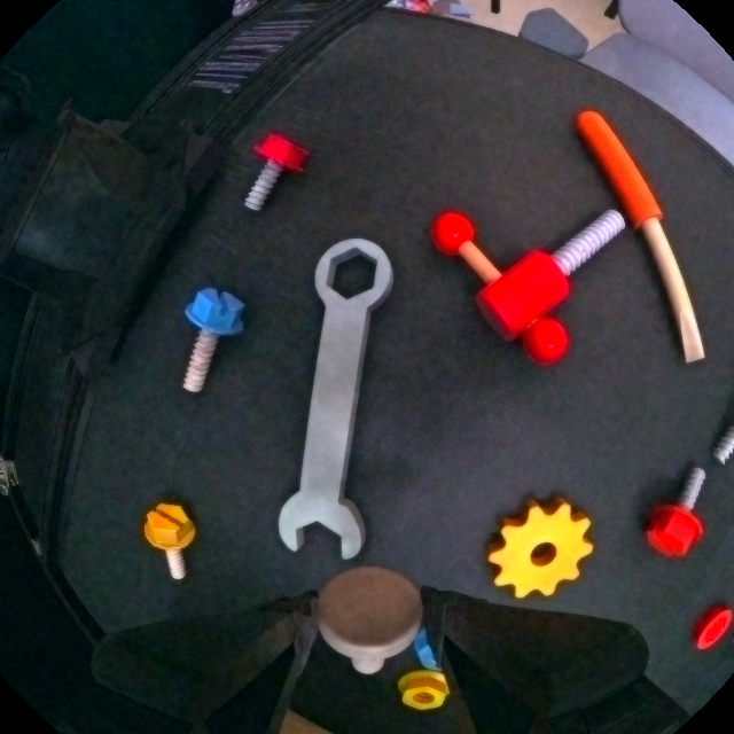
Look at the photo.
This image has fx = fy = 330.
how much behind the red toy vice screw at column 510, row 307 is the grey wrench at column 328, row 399 approximately 3.0 cm
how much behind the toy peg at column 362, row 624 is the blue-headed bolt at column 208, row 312 approximately 7.2 cm
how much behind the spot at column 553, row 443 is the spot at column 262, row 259 approximately 4.3 cm
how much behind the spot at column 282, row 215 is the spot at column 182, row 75 approximately 4.9 cm
